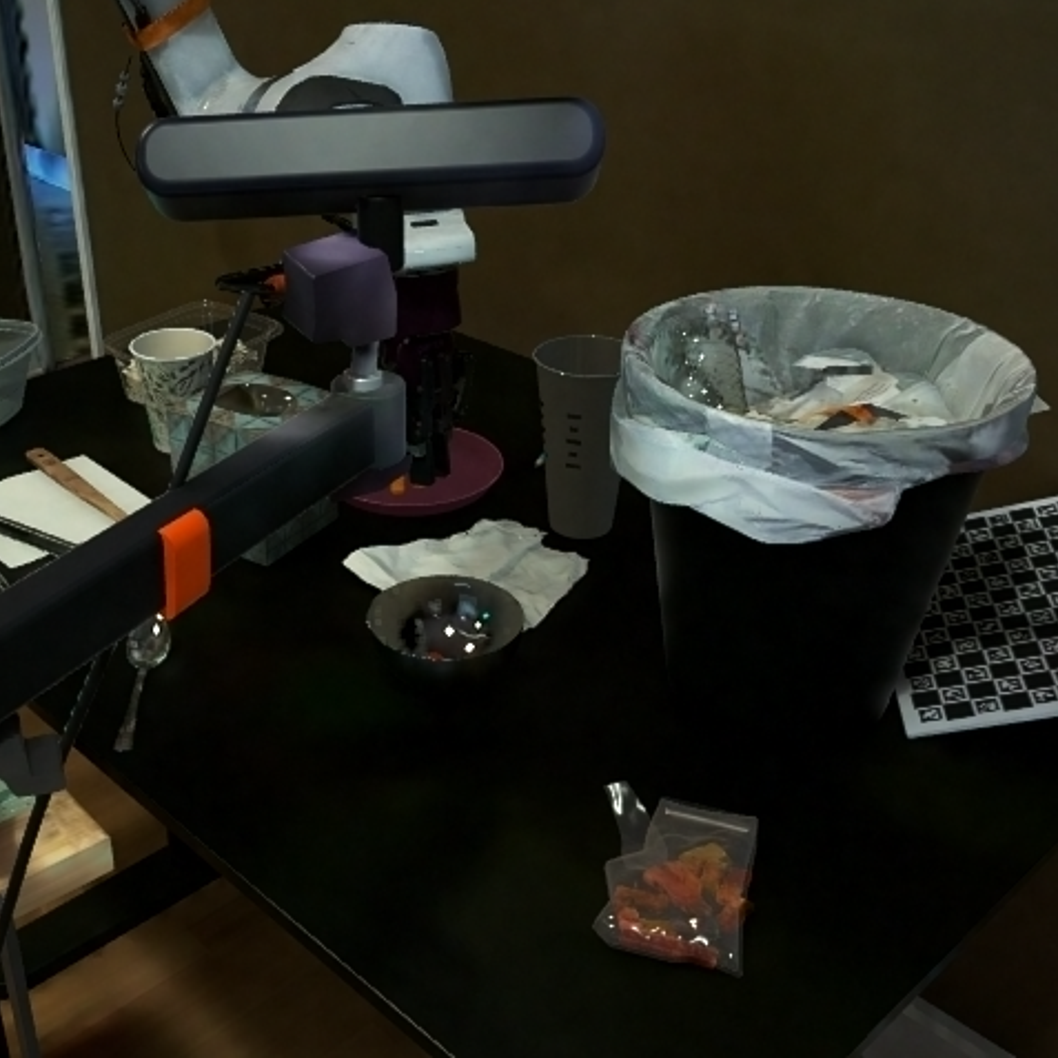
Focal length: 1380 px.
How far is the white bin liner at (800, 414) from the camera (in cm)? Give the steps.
Physical size ≈ 27.1 cm
Edge pixels: (609, 414), (1029, 414)
Size in the image = 1029 − 609 = 420 px
Depth = focal length × physical size / size in the image = 1380 × 27.1 / 420 = 89.0 cm
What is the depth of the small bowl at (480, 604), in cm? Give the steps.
Physical size ≈ 11.7 cm
Edge pixels: (368, 634), (523, 634)
Size in the image = 523 − 368 = 155 px
Depth = focal length × physical size / size in the image = 1380 × 11.7 / 155 = 104.2 cm
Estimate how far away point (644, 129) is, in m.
1.46
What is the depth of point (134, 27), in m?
1.02
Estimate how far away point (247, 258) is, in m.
2.09
